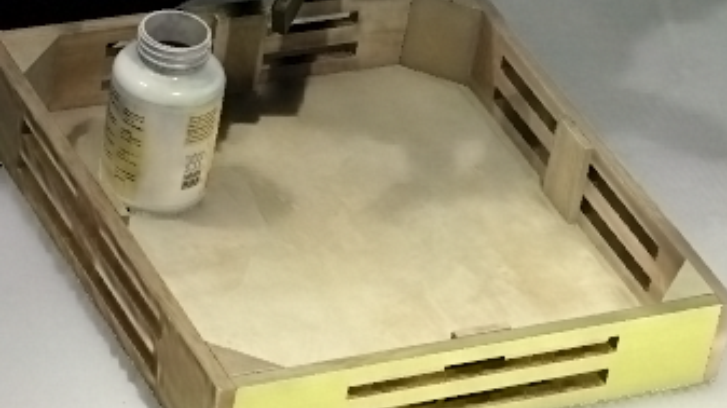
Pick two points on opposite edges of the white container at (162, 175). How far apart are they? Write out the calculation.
Real size ≈ 10.3 cm
Edges: (149, 213), (177, 10)
Size in the image = sqrt((177 - 149)^2 + (213 - 10)^2) = 205 px
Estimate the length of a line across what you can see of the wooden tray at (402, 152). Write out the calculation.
Real size ≈ 29.0 cm
Edges: (63, 261), (618, 158)
Size in the image = sqrt((618 - 63)^2 + (261 - 158)^2) = 564 px
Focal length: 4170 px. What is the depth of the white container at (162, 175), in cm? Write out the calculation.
Depth = focal length * real size / size in the image = 4170 * 10.3 / 205 = 209.5 cm
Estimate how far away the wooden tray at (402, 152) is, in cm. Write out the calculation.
Depth = focal length * real size / size in the image = 4170 * 29.0 / 564 = 214.4 cm
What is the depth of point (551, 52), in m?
2.30
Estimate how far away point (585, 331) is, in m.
2.01
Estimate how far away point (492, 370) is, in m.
2.00
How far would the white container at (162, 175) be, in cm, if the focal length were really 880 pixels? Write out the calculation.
Depth = focal length * real size / size in the image = 880 * 10.3 / 205 = 44.2 cm
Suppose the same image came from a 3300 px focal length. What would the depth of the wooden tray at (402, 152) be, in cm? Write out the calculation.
Depth = focal length * real size / size in the image = 3300 * 29.0 / 564 = 169.7 cm
